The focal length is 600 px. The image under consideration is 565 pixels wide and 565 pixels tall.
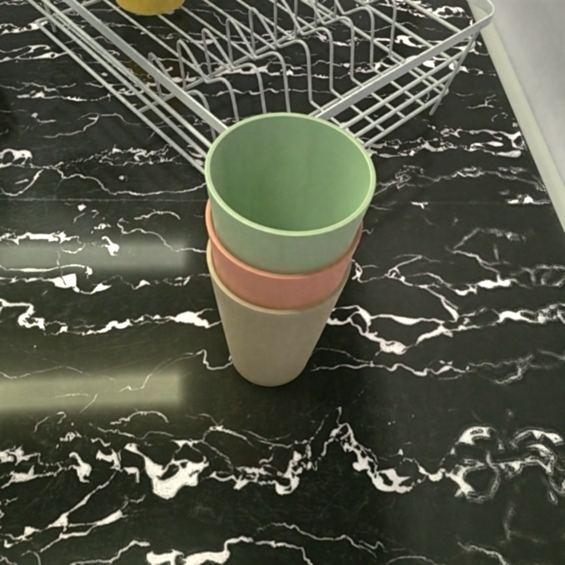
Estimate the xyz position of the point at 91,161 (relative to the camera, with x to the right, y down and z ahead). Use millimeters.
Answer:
(-182, -115, 573)

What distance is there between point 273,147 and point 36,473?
0.883 ft

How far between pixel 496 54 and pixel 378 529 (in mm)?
598

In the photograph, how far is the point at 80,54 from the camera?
663 mm

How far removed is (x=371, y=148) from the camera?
1.996ft

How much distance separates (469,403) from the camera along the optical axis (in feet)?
1.50

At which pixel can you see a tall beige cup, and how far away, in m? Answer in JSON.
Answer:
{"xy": [280, 350], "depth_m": 0.387}

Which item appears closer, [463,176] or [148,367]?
[148,367]

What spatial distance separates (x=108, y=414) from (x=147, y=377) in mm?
38

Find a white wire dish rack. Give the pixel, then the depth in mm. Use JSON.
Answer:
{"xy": [131, 53], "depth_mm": 486}

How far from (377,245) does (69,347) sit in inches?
10.76

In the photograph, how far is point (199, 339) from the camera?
47.2 centimetres

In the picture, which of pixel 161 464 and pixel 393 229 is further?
pixel 393 229

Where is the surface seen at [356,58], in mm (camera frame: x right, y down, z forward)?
(86, -259, 693)

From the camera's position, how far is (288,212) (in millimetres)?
384

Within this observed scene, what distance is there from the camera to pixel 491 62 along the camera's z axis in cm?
70.5

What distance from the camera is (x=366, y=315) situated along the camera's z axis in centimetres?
49.5

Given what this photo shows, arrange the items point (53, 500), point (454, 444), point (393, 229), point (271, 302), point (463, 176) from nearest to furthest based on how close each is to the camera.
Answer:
point (271, 302), point (53, 500), point (454, 444), point (393, 229), point (463, 176)

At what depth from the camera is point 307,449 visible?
0.43 metres
